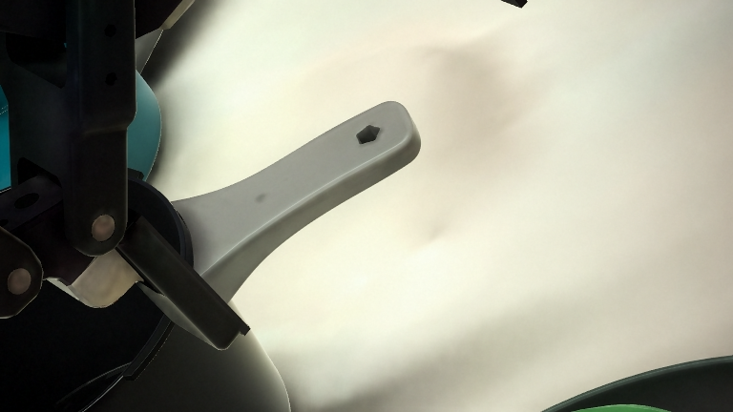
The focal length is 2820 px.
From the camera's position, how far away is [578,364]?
0.792m

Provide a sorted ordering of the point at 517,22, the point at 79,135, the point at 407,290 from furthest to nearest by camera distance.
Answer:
the point at 517,22, the point at 407,290, the point at 79,135

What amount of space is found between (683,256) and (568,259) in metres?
0.040

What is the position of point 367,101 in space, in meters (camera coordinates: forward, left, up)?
(0.923, 0.000, 0.034)

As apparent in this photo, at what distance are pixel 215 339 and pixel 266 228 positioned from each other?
239mm

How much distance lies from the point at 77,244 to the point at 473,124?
376mm

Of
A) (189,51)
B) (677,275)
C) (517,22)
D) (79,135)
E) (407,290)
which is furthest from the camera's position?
(189,51)

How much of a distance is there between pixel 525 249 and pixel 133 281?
31.2 cm

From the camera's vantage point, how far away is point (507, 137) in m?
0.873

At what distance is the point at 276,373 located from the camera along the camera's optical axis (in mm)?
834

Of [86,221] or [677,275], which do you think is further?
[677,275]

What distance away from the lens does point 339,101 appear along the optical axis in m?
0.932

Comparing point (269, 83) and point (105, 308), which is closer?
point (105, 308)

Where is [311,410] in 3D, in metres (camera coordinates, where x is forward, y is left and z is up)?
(0.840, 0.016, -0.061)

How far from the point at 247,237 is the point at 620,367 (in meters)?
0.110

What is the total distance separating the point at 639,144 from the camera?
2.749 ft

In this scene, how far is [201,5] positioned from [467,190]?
184 millimetres

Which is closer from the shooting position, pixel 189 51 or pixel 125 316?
pixel 125 316

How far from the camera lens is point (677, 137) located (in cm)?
83.1

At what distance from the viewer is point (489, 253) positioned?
84.3 cm

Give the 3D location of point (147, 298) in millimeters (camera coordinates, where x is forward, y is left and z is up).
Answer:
(865, 67, -28)

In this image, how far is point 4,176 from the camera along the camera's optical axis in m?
1.002

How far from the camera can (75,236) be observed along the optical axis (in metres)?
0.521
